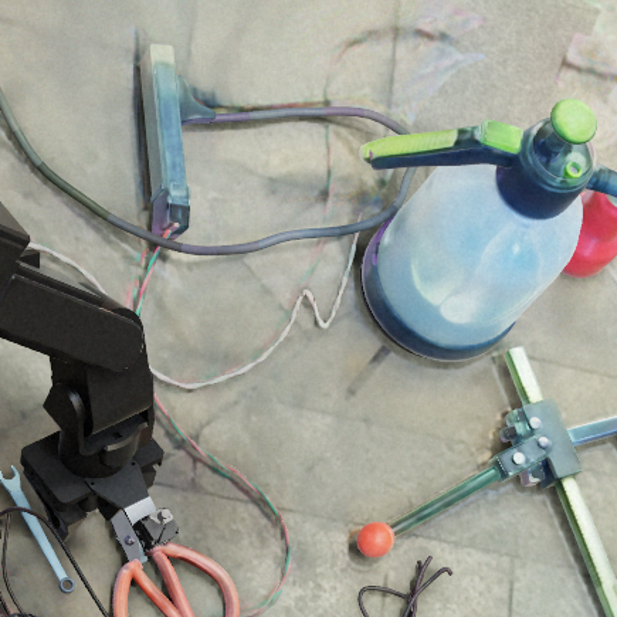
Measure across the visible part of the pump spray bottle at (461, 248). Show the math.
True span ≈ 14.3 cm
Endpoints: (408, 201), (528, 306)
Apparent span = sqrt((528 - 408)^2 + (306 - 201)^2) = 159 px
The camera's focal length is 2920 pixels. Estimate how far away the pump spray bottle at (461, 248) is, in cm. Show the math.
Depth = focal length * true span / apparent span = 2920 * 14.3 / 159 = 262.6 cm
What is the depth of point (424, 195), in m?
2.586
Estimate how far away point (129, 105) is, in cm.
270.4
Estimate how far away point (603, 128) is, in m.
2.880
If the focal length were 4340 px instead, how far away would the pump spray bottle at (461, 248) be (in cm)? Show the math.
Depth = focal length * true span / apparent span = 4340 * 14.3 / 159 = 390.3 cm
